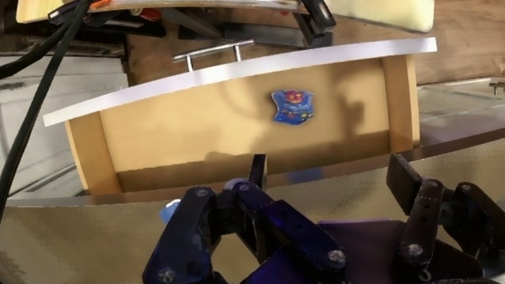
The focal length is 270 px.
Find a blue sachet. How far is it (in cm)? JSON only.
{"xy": [287, 101], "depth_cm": 40.1}
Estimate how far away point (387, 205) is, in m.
0.293
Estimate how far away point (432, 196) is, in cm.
10.6
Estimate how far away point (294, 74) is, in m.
0.422
